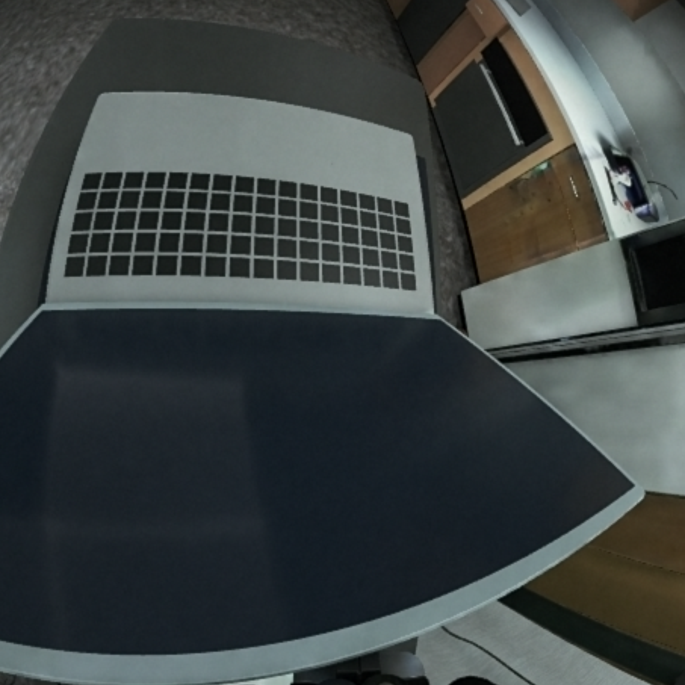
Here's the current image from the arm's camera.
### how far away is the kitchen drawer seen at (570, 183) from the spot at pixel (637, 493)
Measure in cm. Return JSON.
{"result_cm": 145.9}

### The kitchen drawer seen at (570, 183) is how far from the camera? Measure in cm. Return JSON.
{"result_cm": 114.6}

### Depth difference? the spot at pixel (380, 260) vs. the laptop seen at (204, 398). Measure in cm. Return JSON.
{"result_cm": 16.7}

### Along the viewing direction, how far away is the spot at pixel (637, 493)? Measure in cm. Return JSON.
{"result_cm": 13.4}

### Give the 3D distance separating the laptop seen at (204, 398) and the spot at pixel (404, 241). Measure in cm. Return JSON.
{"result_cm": 24.8}

### What's the 3D distance the spot at pixel (46, 230) to the spot at pixel (380, 260)? Measure in cm. Return JSON.
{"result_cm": 39.1}

